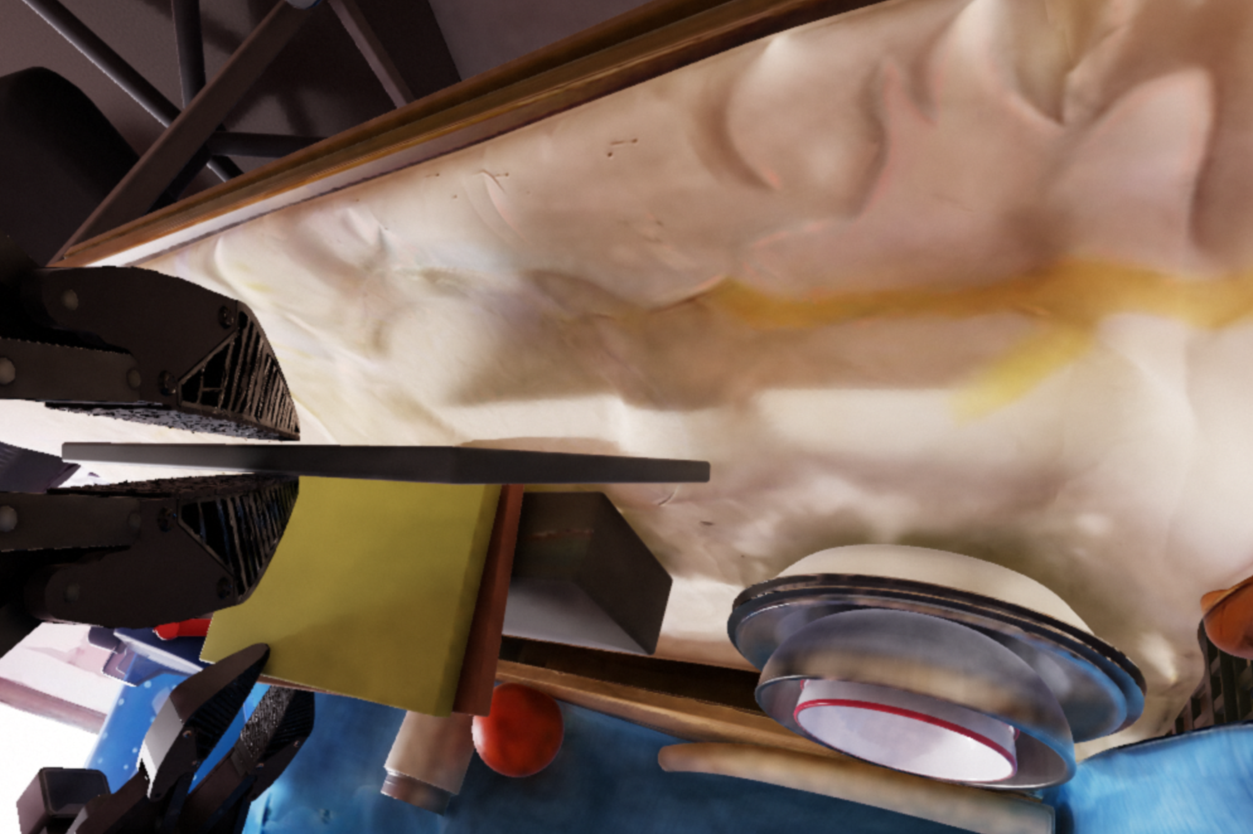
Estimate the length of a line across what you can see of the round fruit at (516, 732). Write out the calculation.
Real span ~ 6.7 cm
Endpoints: (493, 769), (543, 692)
Span in pixels = sqrt((543 - 493)**2 + (769 - 692)**2) = 92 px
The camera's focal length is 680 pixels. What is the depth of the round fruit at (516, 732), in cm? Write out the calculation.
Distance = focal length * real span / span in pixels = 680 * 6.7 / 92 = 49.5 cm
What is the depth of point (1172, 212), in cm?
12.5
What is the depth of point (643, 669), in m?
0.528
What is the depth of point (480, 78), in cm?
31.1
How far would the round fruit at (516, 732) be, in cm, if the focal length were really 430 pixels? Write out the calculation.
Distance = focal length * real span / span in pixels = 430 * 6.7 / 92 = 31.3 cm
